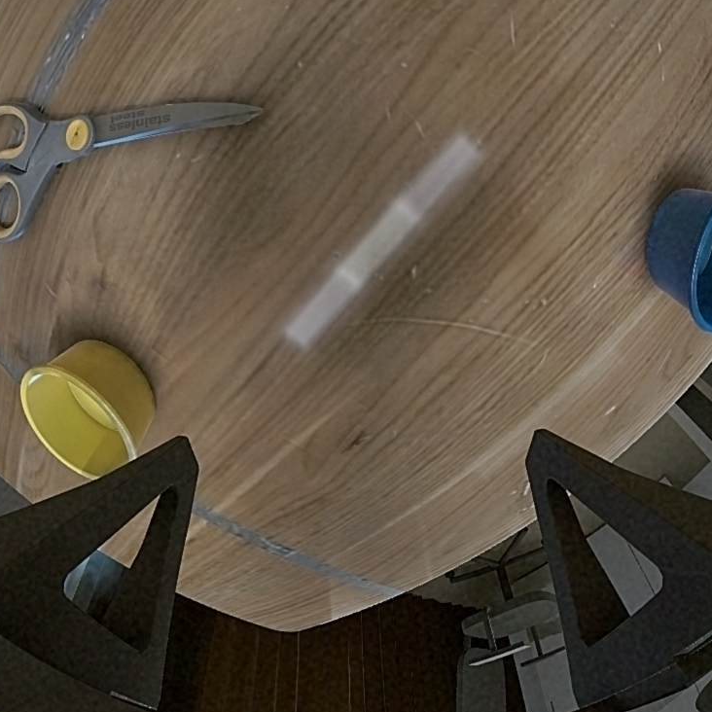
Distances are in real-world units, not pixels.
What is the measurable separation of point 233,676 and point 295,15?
1.871 metres

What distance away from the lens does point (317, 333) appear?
190mm

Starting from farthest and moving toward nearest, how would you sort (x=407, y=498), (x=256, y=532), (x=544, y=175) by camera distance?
(x=256, y=532), (x=407, y=498), (x=544, y=175)

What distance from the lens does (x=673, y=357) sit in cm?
20.4

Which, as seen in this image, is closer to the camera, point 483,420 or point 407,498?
point 483,420

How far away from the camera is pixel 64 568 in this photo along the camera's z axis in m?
0.046

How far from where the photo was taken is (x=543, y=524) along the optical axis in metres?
0.090

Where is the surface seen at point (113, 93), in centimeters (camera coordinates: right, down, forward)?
(-12.1, -12.2, 12.4)

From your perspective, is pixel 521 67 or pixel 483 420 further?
pixel 483 420

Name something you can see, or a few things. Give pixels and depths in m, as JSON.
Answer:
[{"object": "yellow cup", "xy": [100, 409], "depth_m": 0.215}, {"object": "grey scissors", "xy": [93, 133], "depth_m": 0.124}]

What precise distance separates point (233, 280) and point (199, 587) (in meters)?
0.380

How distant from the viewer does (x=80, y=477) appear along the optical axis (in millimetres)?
264

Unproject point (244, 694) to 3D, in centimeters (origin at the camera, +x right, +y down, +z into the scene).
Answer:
(-44.5, 139.5, 106.0)

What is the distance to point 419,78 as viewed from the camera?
12.8cm

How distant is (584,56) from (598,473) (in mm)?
183

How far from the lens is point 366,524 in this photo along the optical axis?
275 mm

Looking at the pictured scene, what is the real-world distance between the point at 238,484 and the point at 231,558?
0.123m

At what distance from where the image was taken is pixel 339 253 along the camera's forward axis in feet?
0.554
